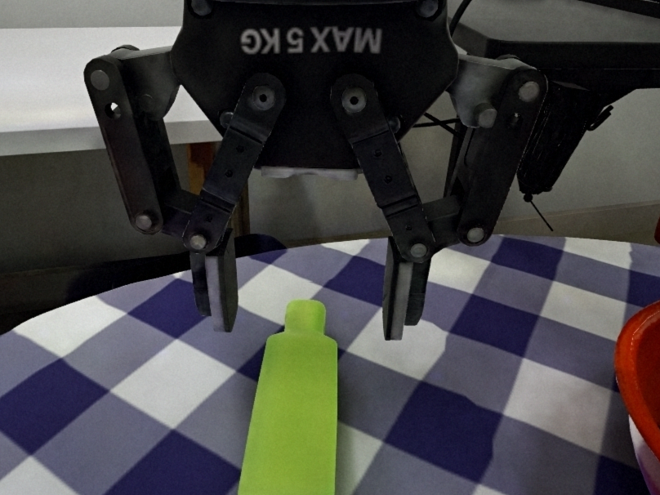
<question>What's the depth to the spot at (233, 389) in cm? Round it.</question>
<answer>25 cm.</answer>
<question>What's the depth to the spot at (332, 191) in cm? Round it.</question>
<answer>158 cm.</answer>
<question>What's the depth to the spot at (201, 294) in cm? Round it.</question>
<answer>20 cm.</answer>
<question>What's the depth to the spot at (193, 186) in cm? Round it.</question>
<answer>134 cm.</answer>
